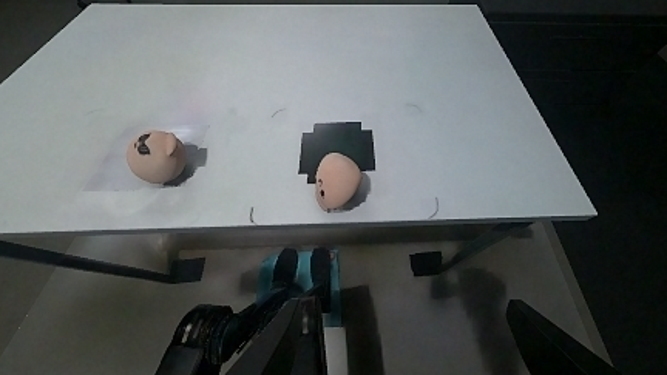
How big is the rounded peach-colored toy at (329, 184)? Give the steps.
True size ≈ 8.7 cm
Endpoints: (316, 198), (353, 162)
Apparent size = √((353 − 316)² + (198 − 162)²) = 52 px
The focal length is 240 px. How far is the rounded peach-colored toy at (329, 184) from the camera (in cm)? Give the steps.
Depth = focal length × true size / apparent size = 240 × 8.7 / 52 = 40.2 cm
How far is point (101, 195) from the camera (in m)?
0.43
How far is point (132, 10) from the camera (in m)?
0.77
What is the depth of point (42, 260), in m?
0.60
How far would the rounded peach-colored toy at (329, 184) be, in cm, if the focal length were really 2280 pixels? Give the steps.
Depth = focal length × true size / apparent size = 2280 × 8.7 / 52 = 381.5 cm
